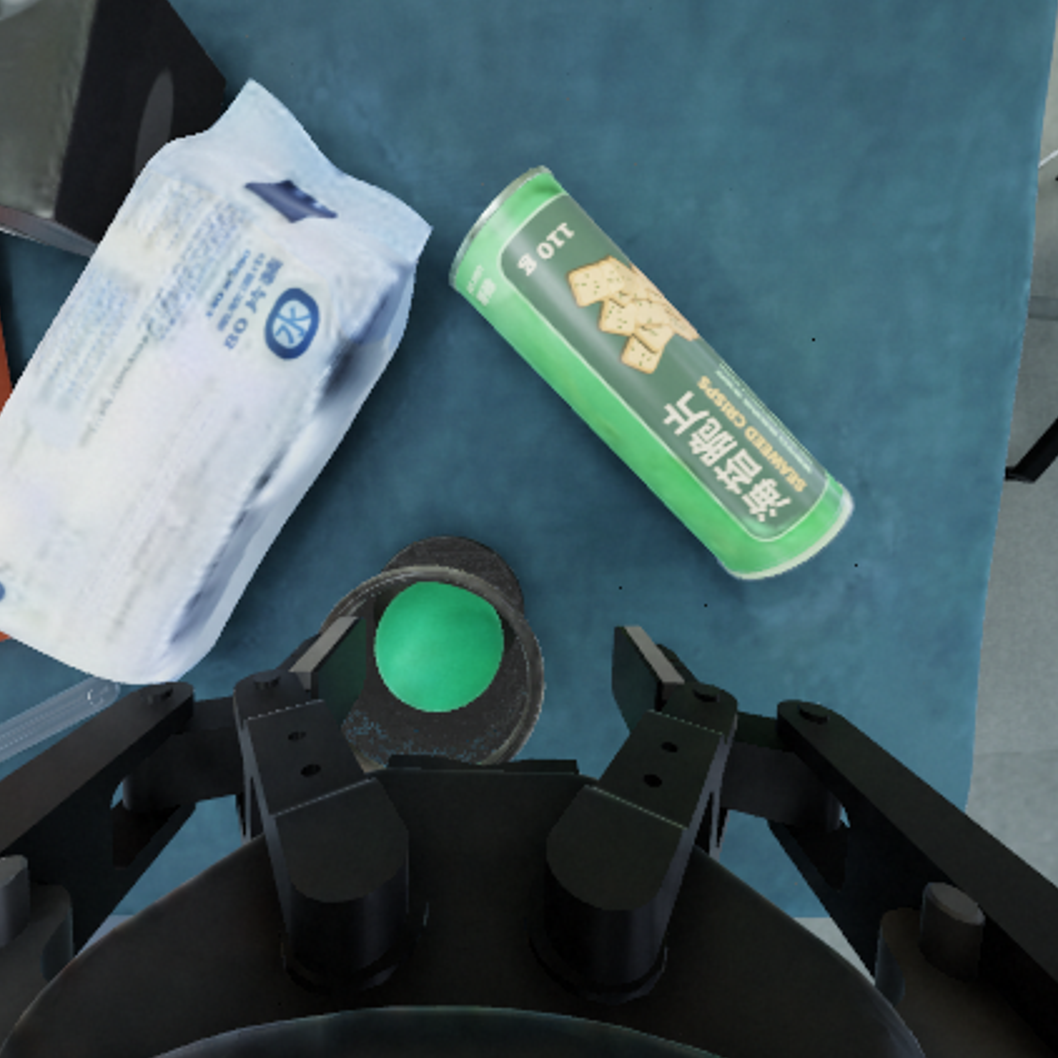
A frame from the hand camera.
- Which of the two, the green chips can located at column 730, row 482 or the clear test tube, is further from the camera?
- the clear test tube
- What length does the green chips can located at column 730, row 482 have (m)?
- 0.19 metres
